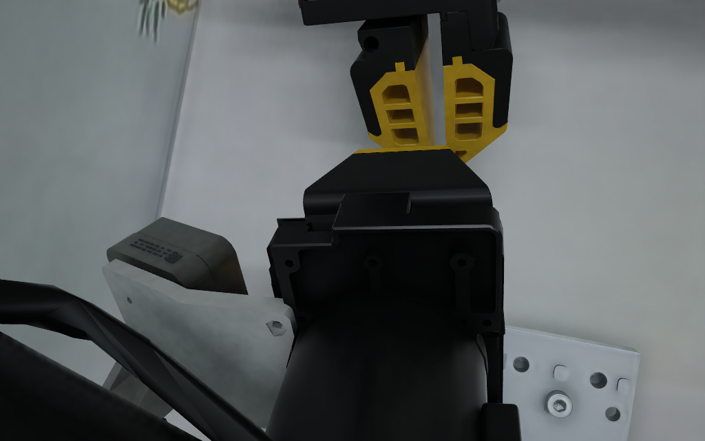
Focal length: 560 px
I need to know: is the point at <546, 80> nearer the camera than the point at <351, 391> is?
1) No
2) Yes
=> 1
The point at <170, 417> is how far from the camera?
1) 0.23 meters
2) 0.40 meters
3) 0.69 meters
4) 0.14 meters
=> 2
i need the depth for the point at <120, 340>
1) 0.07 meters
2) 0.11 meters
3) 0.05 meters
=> 2
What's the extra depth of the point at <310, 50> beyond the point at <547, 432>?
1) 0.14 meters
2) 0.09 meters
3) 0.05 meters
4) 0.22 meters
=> 2
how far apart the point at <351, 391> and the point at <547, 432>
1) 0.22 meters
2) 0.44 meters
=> 1
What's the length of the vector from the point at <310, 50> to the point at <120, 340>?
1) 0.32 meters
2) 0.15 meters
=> 1
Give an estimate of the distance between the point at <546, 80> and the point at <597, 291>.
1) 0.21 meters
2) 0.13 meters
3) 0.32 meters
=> 2
